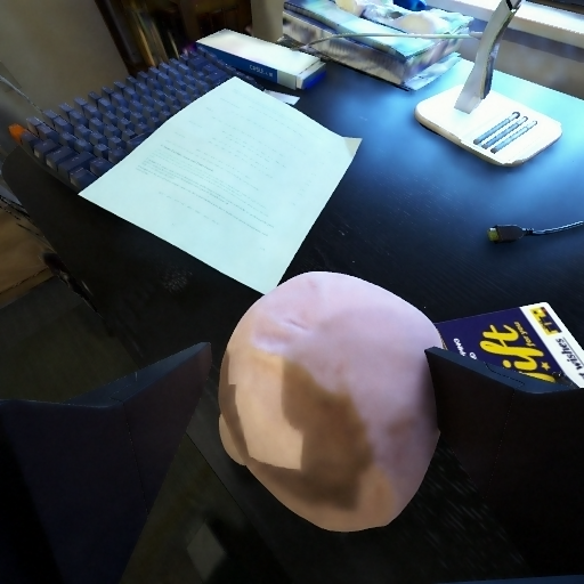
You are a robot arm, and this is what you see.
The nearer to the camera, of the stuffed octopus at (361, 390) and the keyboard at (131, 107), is the stuffed octopus.
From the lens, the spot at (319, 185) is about 30.2 cm away.
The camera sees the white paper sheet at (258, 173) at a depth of 28.8 cm.
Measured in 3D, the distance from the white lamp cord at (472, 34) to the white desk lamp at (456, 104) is 7.7 cm.
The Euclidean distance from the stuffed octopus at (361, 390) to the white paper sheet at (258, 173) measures 28.4 cm.
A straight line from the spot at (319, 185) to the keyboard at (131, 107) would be 26.8 cm long.
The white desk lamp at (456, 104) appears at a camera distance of 37.4 cm.
